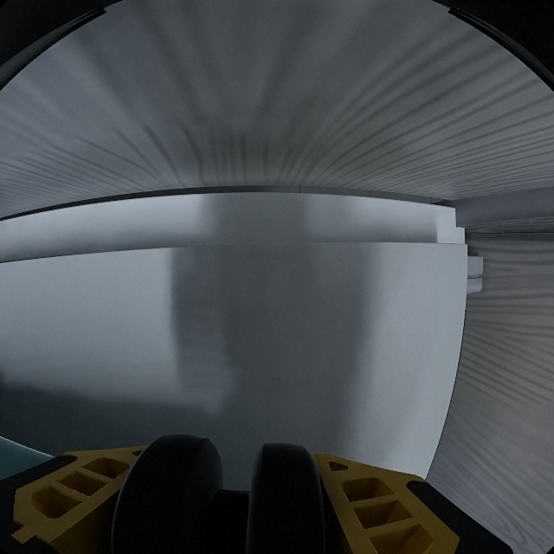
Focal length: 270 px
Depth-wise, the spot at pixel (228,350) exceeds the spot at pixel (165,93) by 10.0 cm.
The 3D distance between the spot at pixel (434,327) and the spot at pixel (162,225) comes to 24.7 cm.
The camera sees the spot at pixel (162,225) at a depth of 21.4 cm.
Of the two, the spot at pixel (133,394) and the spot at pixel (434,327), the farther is the spot at pixel (434,327).
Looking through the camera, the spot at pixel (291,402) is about 17.9 cm away.
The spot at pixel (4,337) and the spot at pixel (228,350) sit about 20.5 cm from each other.
